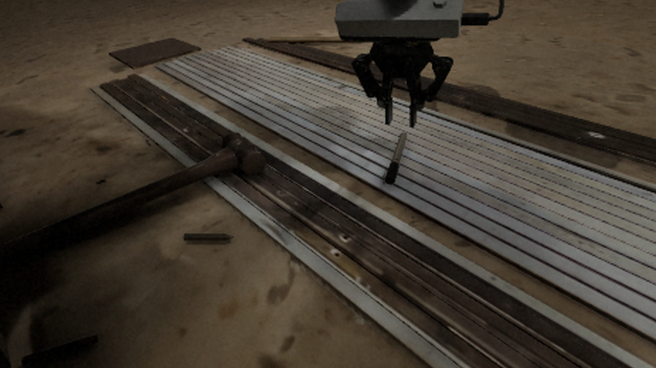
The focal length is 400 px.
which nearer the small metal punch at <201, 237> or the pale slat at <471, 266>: The pale slat.
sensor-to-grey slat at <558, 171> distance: 22 in.
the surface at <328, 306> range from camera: 16 in.
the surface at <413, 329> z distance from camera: 15 in.
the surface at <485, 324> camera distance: 15 in.
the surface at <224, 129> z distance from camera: 29 in.
